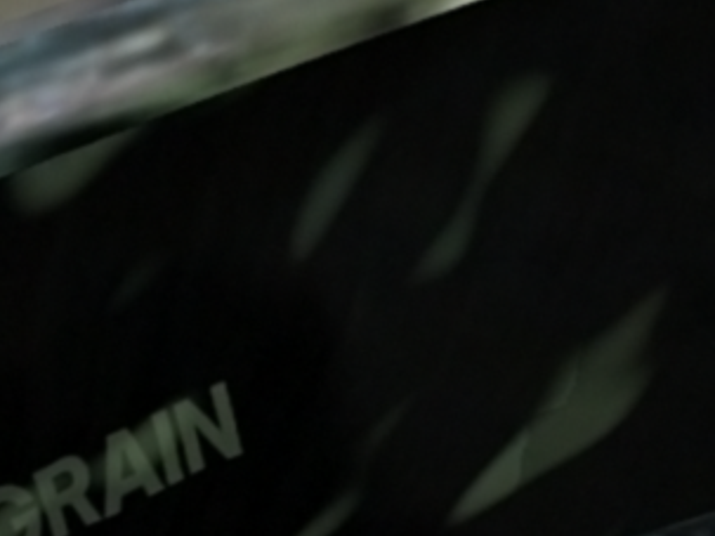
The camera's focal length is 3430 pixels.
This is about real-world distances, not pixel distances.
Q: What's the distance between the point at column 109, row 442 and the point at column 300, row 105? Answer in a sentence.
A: They're about 69 millimetres apart.
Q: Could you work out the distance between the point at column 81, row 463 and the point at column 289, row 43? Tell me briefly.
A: Looks like 82 millimetres.
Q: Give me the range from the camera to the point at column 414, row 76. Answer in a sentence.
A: It's about 620 millimetres away.
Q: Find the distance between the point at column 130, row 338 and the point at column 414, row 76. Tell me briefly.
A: approx 73 millimetres
